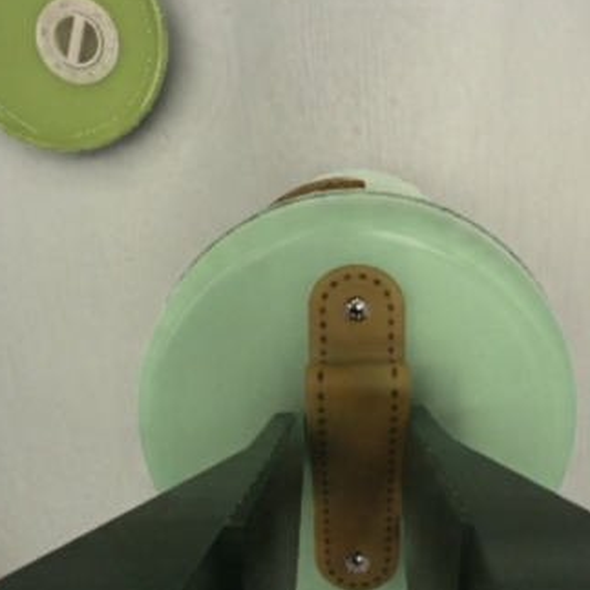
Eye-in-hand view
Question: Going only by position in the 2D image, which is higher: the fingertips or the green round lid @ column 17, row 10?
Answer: the green round lid @ column 17, row 10

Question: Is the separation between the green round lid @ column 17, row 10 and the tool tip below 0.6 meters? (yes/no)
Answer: yes

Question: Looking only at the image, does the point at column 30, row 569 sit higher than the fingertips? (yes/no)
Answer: no

